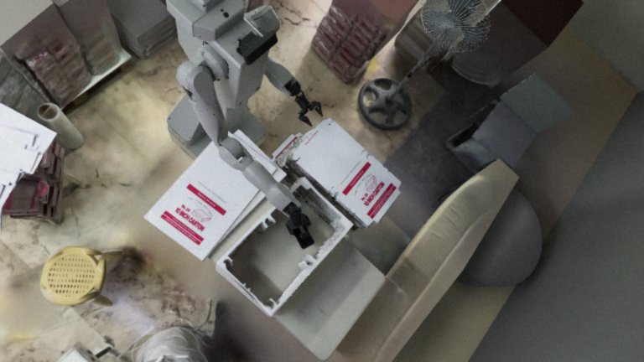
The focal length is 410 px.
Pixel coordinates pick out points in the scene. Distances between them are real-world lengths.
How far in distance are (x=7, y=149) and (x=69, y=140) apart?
742 mm

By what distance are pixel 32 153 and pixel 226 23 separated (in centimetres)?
118.1

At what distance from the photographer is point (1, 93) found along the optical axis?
2139 mm

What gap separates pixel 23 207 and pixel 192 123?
1.045m

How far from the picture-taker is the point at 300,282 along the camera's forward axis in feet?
6.939

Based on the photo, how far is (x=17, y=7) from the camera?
6.695 ft

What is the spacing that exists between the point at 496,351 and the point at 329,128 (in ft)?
6.665

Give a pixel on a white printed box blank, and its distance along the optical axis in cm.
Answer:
[205, 202], 223.2 cm

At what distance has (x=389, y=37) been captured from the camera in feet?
10.061

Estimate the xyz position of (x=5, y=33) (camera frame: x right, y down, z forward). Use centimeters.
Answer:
(-152.6, -71.0, 199.7)

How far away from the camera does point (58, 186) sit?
2294 millimetres

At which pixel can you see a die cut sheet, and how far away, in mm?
(277, 173), 2387 mm

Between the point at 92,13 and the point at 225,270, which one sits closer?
the point at 225,270

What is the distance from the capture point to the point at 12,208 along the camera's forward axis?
1.925m

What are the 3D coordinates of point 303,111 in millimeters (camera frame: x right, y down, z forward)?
(-104, -385, 2275)

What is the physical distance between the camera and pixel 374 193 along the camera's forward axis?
7.798ft

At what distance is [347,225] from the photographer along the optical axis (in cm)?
225.5

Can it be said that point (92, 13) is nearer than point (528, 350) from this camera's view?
Yes
